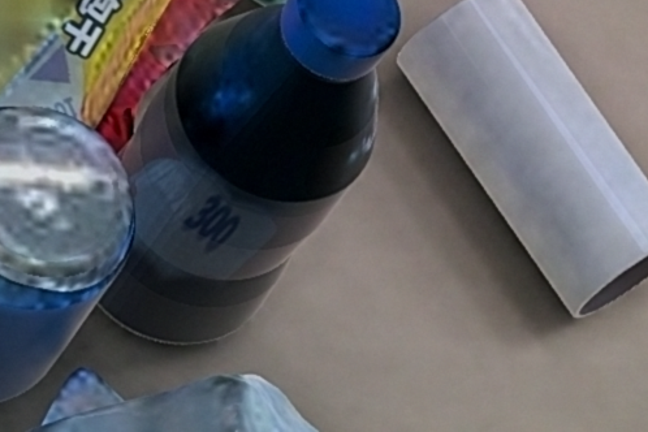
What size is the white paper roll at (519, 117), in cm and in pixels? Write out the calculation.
Real span ~ 10.9 cm
Edges: (445, 10), (636, 286)
Span in the image = sqrt((636 - 445)**2 + (286 - 10)**2) = 336 px
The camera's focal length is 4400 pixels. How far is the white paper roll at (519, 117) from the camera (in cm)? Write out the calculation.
Depth = focal length * real span / span in the image = 4400 * 10.9 / 336 = 142.7 cm
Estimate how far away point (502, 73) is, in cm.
138.0
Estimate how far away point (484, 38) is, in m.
1.383
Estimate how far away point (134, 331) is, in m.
1.318
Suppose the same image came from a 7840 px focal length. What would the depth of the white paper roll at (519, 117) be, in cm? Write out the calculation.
Depth = focal length * real span / span in the image = 7840 * 10.9 / 336 = 254.3 cm
